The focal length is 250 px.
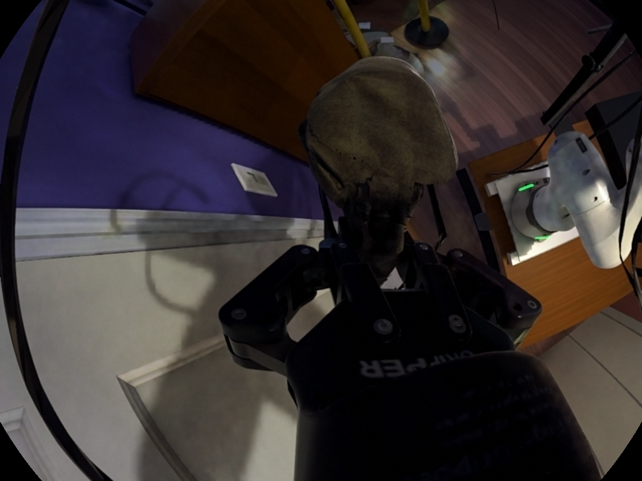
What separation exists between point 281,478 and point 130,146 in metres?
0.500

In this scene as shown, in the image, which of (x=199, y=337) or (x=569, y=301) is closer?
(x=199, y=337)

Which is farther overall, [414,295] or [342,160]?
[342,160]

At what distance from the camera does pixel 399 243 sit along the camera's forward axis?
0.423 ft

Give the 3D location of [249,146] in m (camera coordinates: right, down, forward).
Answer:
(-0.208, -0.273, 0.688)

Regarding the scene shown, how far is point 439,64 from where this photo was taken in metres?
1.384

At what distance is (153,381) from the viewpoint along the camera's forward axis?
17.9 centimetres

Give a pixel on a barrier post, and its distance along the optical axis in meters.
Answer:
[421, 7], 1.122 meters

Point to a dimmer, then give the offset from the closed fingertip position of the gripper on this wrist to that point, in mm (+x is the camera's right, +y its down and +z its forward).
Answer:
(249, 185), offset (-187, -112, 356)

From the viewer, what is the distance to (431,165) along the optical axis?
0.401 feet

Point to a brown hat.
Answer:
[360, 156]

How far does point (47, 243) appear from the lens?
141mm

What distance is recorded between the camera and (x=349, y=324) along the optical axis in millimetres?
81

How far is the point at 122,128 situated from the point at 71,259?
0.855 feet

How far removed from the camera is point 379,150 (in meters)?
0.124

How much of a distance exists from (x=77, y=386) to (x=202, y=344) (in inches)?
5.83

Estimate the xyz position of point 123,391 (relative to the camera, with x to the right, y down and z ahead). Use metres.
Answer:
(-0.167, 0.129, 0.142)

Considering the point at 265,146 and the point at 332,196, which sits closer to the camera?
the point at 332,196

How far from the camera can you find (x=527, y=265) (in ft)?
1.991

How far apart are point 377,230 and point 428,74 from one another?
1902mm
